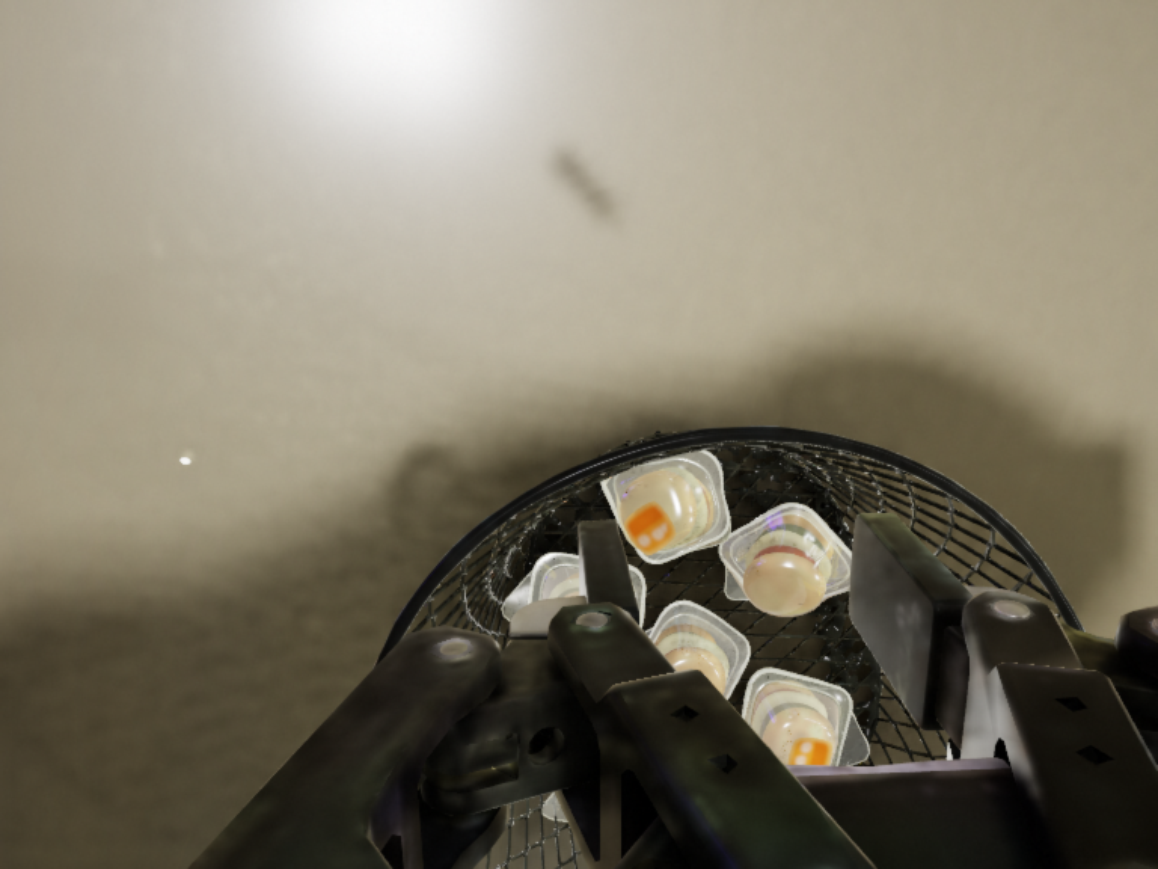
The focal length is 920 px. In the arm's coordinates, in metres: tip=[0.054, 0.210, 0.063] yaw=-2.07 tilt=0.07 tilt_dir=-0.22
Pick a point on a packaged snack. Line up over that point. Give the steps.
Packaged snack: pixel (777, 568)
Going straight down, the gripper lands at: (666, 437)
Gap right in the picture ≈ 0.032 m
Gap up in the picture ≈ -0.038 m
Picture right, in the arm's axes = (cos(yaw), sin(yaw)) = (cos(-2.07), sin(-2.07)) = (-0.479, -0.878)
Picture up, in the arm's axes = (-sin(yaw), cos(yaw)) = (0.878, -0.479)
Move = gap right · picture right + gap up · picture up = 0.032 · (-0.479, -0.878) + (-0.038) · (0.878, -0.479) = (-0.049, -0.010) m
Goal = tip + move = (0.054, 0.210) + (-0.049, -0.010) = (0.005, 0.200) m
Distance to move = √((-0.049)² + (-0.010)²) = 0.050 m
Already lined up (within 0.02 m)? 0.050 ≥ 0.02, so no
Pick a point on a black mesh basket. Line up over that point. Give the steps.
Black mesh basket: pixel (766, 441)
Going straight down, the gripper lands at: (666, 437)
Gap right in the picture ≈ 0.011 m
Gap up in the picture ≈ 0.018 m
Picture right, in the arm's axes = (cos(yaw), sin(yaw)) = (cos(-2.07), sin(-2.07)) = (-0.479, -0.878)
Picture up, in the arm's axes = (-sin(yaw), cos(yaw)) = (0.878, -0.479)
Move = gap right · picture right + gap up · picture up = 0.011 · (-0.479, -0.878) + 0.018 · (0.878, -0.479) = (0.011, -0.018) m
Goal = tip + move = (0.054, 0.210) + (0.011, -0.018) = (0.065, 0.192) m
Distance to move = √(0.011² + (-0.018)²) = 0.021 m
Already lined up (within 0.02 m)? 0.021 ≥ 0.02, so no
